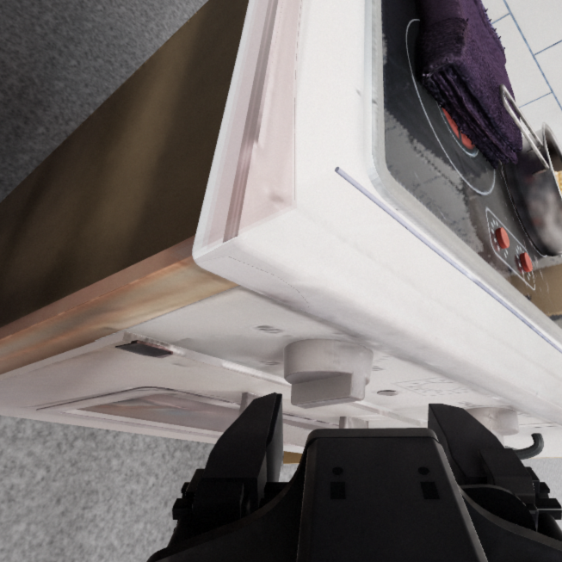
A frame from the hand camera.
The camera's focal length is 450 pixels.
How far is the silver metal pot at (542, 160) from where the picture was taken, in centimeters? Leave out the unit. 25.9
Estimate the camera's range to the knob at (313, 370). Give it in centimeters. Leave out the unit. 19.4
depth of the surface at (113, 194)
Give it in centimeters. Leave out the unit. 32.3
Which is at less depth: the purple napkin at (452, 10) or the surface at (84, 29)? purple napkin at (452, 10)
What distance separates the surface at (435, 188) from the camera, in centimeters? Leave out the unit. 19.4
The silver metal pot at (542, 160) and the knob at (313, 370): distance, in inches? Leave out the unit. 7.7
